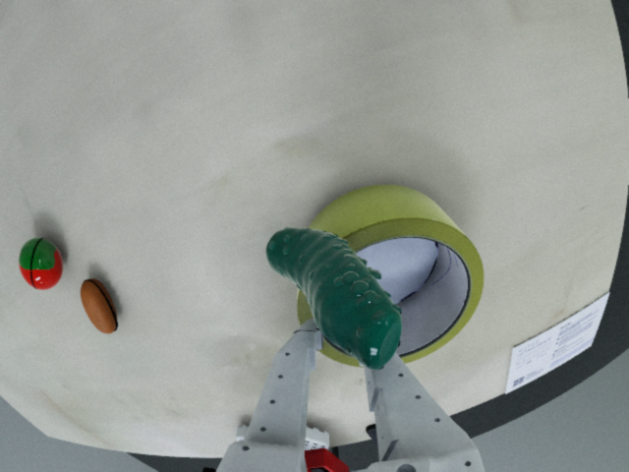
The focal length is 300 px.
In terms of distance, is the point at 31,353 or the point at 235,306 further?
the point at 31,353

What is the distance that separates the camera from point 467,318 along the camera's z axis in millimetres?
148

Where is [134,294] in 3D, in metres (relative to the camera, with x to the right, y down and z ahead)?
(-0.137, 0.044, 0.196)

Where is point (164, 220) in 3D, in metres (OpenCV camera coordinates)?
(-0.092, -0.009, 0.169)

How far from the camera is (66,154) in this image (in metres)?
0.144

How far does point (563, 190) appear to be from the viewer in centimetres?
16.1

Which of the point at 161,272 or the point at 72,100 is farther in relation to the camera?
the point at 161,272

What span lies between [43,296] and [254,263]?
22.8cm

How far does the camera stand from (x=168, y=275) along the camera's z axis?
18.8 centimetres

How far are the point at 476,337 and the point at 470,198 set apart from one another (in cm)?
13.5

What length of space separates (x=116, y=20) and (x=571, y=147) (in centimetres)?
29.5

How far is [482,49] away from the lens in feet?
0.403

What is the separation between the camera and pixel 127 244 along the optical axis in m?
0.176

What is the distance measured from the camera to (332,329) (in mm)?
78

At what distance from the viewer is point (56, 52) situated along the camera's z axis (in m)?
0.112

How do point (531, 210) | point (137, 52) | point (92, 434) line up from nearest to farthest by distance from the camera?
point (137, 52) < point (531, 210) < point (92, 434)

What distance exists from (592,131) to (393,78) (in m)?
0.158

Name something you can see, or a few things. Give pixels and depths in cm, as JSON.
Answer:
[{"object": "brown oval toy", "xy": [104, 313], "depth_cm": 18.2}, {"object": "green cucumber", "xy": [354, 324], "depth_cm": 7.1}, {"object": "paper sheet", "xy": [563, 340], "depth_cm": 23.9}]
